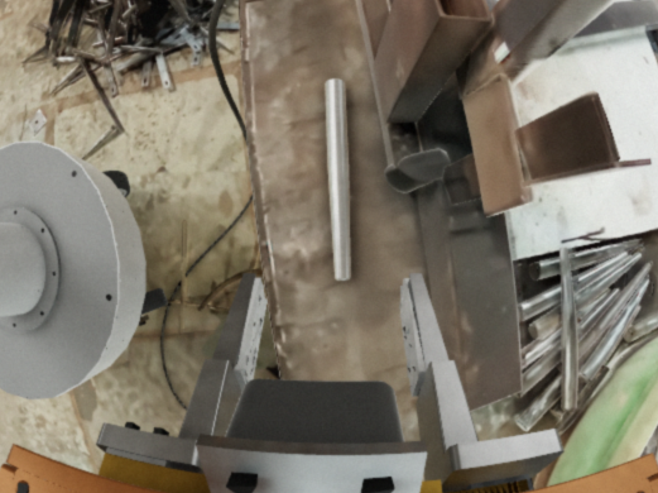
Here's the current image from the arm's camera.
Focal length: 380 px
the surface at (x=42, y=434) range from camera	89.5 centimetres
closest between the surface at (x=287, y=181) and the surface at (x=126, y=322)	the surface at (x=287, y=181)
the silver metal rod near (x=336, y=134) depth	26.7 centimetres
the surface at (x=286, y=161)-the surface at (x=77, y=450) closer to camera	the surface at (x=286, y=161)
the surface at (x=19, y=281) behind the surface at (x=349, y=282) (depth)	23.7 centimetres
the silver metal rod near (x=336, y=134)–the surface at (x=126, y=322) distance	63.4 centimetres
